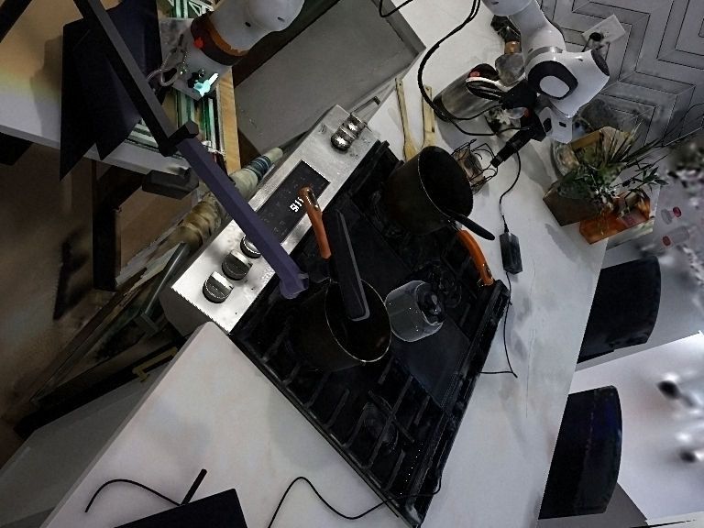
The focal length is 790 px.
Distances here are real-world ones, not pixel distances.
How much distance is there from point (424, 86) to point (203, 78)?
2.282 feet

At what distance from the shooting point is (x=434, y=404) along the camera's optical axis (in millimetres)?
1716

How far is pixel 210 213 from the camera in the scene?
1654 millimetres

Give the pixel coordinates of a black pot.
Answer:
(436,187)

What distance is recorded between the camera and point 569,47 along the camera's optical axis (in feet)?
9.201

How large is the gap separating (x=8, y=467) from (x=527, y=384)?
1271 millimetres

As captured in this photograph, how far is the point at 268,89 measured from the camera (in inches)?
104.70

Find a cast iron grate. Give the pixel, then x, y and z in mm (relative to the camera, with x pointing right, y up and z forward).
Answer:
[459,274], at (268, -26, 1954)

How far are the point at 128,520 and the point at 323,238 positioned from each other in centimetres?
57.9

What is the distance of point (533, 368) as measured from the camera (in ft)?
6.861

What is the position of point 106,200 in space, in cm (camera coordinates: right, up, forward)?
(-70.2, 18.2, 224.8)

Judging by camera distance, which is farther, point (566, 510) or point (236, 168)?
point (566, 510)

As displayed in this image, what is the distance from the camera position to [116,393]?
63.44 inches

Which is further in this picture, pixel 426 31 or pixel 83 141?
pixel 426 31

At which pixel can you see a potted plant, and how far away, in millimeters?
(580, 204), 2431 millimeters

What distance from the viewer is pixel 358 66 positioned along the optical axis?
8.104 ft

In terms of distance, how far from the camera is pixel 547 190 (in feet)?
8.337

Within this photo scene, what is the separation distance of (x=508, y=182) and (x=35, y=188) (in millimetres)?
1400

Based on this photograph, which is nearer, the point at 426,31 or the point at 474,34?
the point at 426,31

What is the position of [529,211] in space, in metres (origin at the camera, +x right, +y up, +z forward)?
(0.543, 0.161, 2.402)
